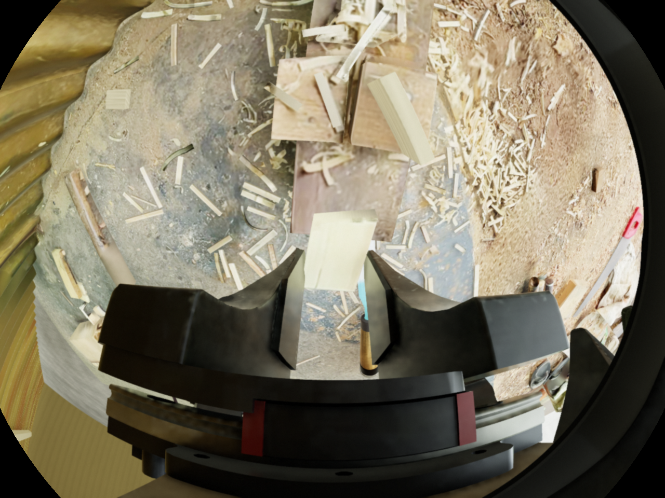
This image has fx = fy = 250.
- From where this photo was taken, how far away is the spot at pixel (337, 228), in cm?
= 13.1
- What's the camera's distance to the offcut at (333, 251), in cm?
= 13.9
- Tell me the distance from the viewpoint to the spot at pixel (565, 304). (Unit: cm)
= 58.6
